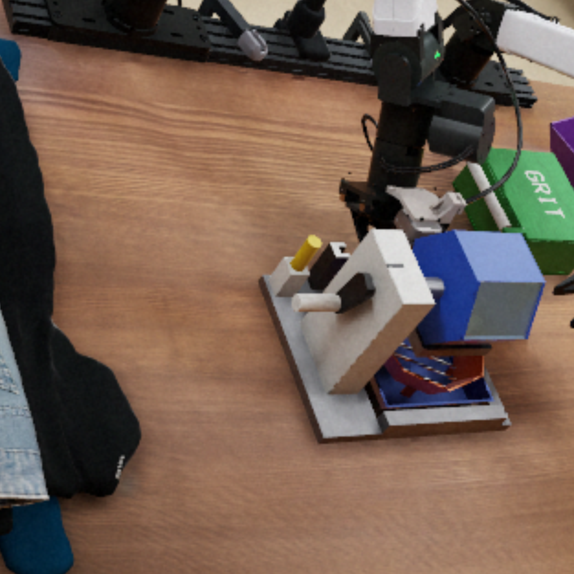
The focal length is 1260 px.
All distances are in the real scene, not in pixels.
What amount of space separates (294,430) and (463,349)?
204 millimetres

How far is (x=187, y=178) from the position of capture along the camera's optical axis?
1435 mm

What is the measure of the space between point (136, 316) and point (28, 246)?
124mm

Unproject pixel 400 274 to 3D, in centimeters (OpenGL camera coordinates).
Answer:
(11.1, 1.2, -121.9)

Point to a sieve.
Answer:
(466, 375)

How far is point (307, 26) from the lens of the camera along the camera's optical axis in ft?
5.325

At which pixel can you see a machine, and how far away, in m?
(323, 314), 1.311 m

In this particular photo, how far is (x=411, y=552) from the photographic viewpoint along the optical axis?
1244 millimetres

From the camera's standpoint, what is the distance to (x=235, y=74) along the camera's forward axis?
5.218 feet

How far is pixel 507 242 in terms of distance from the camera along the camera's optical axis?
1293 mm

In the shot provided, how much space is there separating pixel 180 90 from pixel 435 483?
56.1cm

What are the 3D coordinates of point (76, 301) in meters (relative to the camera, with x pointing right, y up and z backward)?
(-0.205, -0.015, -1.255)

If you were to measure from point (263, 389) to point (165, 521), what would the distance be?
0.201 m

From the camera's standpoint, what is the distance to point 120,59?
1.508 meters

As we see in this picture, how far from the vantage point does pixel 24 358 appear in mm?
1158

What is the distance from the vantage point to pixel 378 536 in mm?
1238
